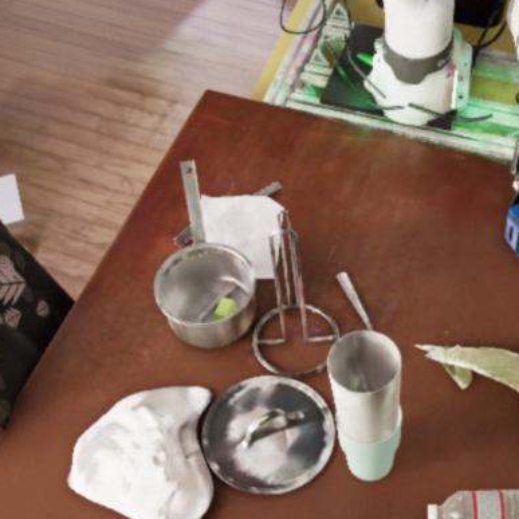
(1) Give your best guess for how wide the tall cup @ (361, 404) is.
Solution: 0.08 m
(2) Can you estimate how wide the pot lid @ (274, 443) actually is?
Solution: 0.19 m
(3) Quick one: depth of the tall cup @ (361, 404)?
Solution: 1.29 m
